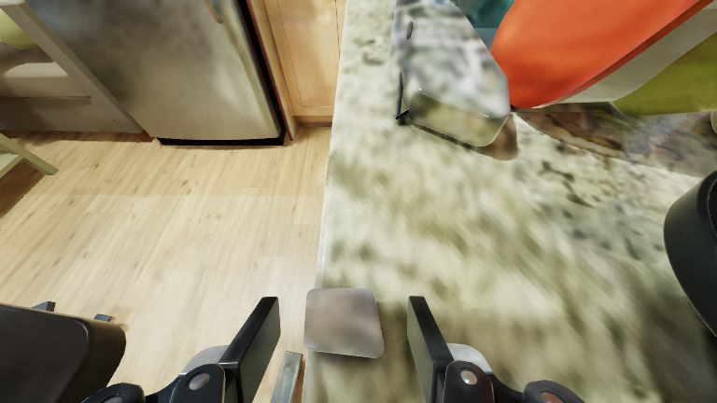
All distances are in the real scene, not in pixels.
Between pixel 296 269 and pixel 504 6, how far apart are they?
3.865ft

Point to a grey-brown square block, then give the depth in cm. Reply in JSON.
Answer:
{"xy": [336, 310], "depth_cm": 11.1}

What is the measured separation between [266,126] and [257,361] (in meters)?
1.364

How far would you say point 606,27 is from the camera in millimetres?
160

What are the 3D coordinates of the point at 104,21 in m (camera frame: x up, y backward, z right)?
(0.674, -0.867, -0.955)

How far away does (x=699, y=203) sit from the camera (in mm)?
72

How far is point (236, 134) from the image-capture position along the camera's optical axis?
51.32 inches

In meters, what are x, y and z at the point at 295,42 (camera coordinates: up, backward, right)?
(0.752, -1.091, -0.298)

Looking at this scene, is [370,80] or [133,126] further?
[133,126]

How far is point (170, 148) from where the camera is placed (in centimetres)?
141.6

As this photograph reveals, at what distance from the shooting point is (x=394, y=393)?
4.17 inches

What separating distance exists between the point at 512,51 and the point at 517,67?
0.096 ft

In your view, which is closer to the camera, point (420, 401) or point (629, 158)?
point (420, 401)

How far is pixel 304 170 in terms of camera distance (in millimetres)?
1316

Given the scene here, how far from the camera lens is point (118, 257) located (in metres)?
1.025

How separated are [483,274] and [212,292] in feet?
3.602

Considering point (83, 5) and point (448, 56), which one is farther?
point (83, 5)

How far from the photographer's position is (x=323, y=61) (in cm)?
115.9

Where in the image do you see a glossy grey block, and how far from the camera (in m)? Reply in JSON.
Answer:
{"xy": [442, 69], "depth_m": 0.203}
